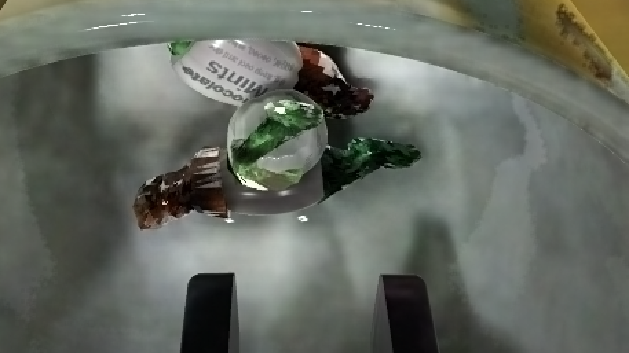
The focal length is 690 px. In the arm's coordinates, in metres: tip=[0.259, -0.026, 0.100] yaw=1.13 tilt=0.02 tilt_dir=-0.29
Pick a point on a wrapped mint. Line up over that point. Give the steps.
Wrapped mint: pixel (204, 180)
Going straight down, the gripper lands at: (297, 175)
Gap right in the image ≈ -0.019 m
Gap up in the image ≈ -0.004 m
Image right, in the arm's axes = (cos(yaw), sin(yaw)) = (cos(1.13), sin(1.13)) = (0.427, 0.904)
Image up, in the arm's axes = (-sin(yaw), cos(yaw)) = (-0.904, 0.427)
Move = gap right × image right + gap up × image up = -0.019 × (0.427, 0.904) + (-0.004) × (-0.904, 0.427) = (-0.004, -0.019) m
Goal = tip + move = (0.259, -0.026) + (-0.004, -0.019) = (0.255, -0.045) m
Length of the move = √((-0.004)² + (-0.019)²) = 0.019 m
Lined up before the move (within 0.02 m)? 0.019 < 0.02, so yes
